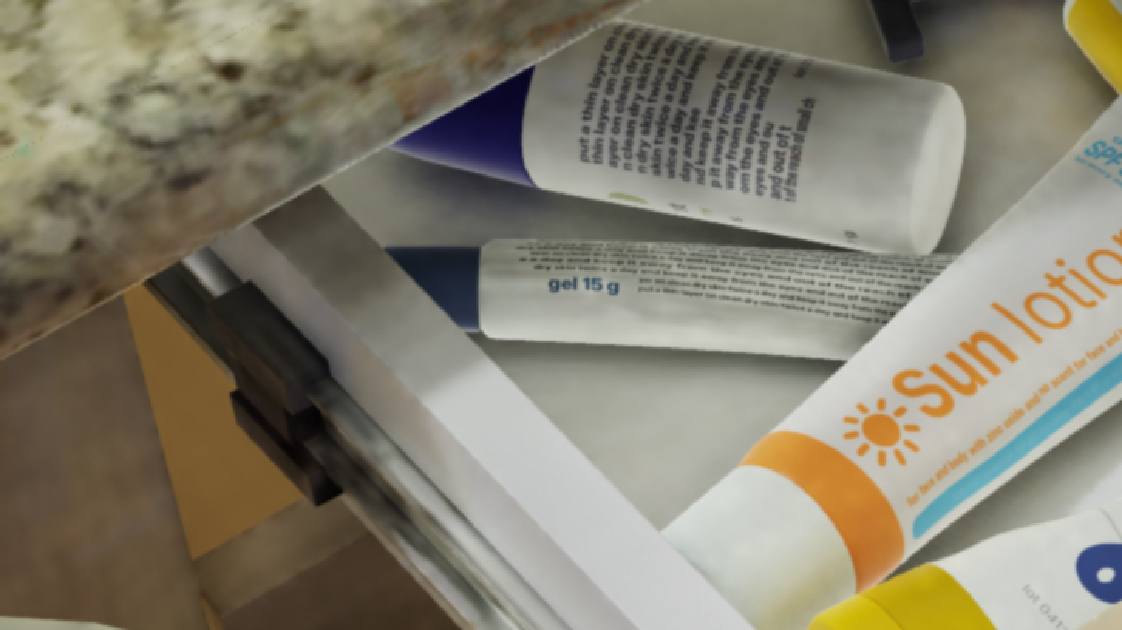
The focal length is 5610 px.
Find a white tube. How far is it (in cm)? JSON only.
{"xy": [1053, 314], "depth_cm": 109.5}
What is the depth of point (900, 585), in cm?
103.7
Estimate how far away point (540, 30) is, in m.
1.050
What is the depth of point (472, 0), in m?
1.035
